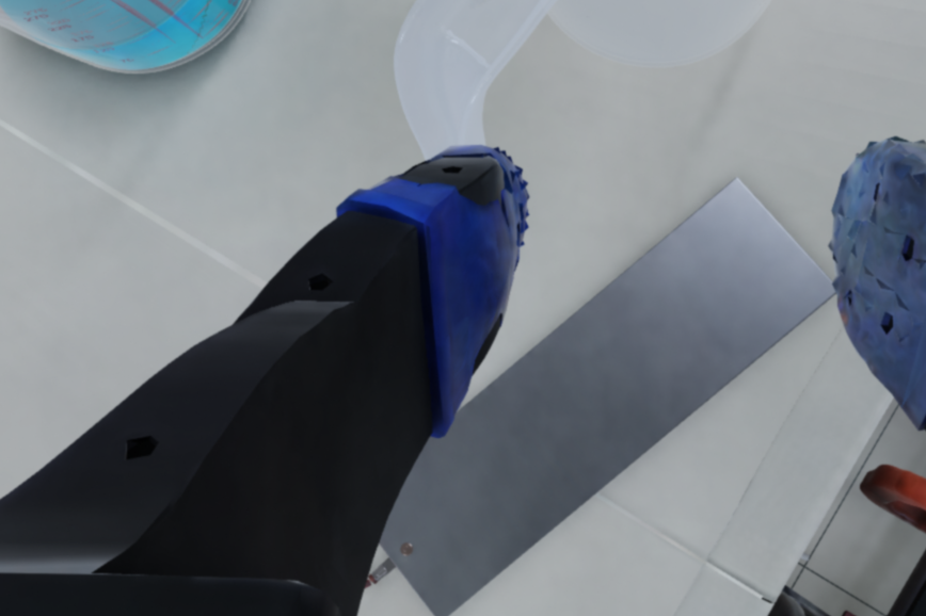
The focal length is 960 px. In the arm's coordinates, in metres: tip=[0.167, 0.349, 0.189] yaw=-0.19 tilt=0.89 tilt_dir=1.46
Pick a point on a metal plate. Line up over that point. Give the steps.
Metal plate: at (601, 375)
Going straight down, the gripper lands at: (667, 293)
Offset right in the image ≈ -0.020 m
Offset up in the image ≈ -0.024 m
Image right, in the arm's axes = (cos(yaw), sin(yaw)) = (cos(-0.19), sin(-0.19)) = (0.982, -0.189)
Image up, in the arm's axes = (-sin(yaw), cos(yaw)) = (0.189, 0.982)
Move = offset right × image right + offset up × image up = -0.020 × (0.982, -0.189) + (-0.024) × (0.189, 0.982) = (-0.024, -0.020) m
Target = tip + move = (0.167, 0.349) + (-0.024, -0.020) = (0.143, 0.329) m
Length of the move = √((-0.024)² + (-0.020)²) = 0.031 m
Lined up already (within 0.02 m)? 0.031 ≥ 0.02, so no
